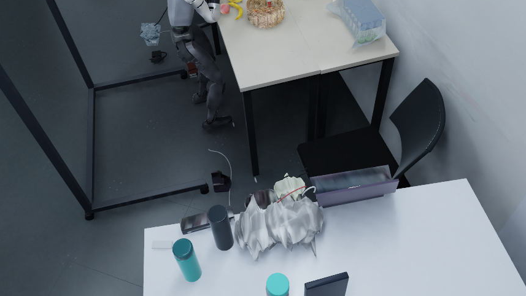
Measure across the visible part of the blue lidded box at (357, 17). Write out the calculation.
Actual size ≈ 18.2 cm
Opposite edges: (346, 25), (376, 6)
Size in pixels = √((376 - 346)² + (25 - 6)²) = 36 px
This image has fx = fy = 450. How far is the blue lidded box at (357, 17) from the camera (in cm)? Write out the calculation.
Depth = focal length · actual size / size in pixels = 450 · 18.2 / 36 = 227.5 cm
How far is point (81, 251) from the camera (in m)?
2.516
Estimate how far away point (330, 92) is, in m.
3.127
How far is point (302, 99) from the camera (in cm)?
310.6
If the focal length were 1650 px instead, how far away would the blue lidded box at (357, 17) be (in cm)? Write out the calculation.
Depth = focal length · actual size / size in pixels = 1650 · 18.2 / 36 = 834.2 cm
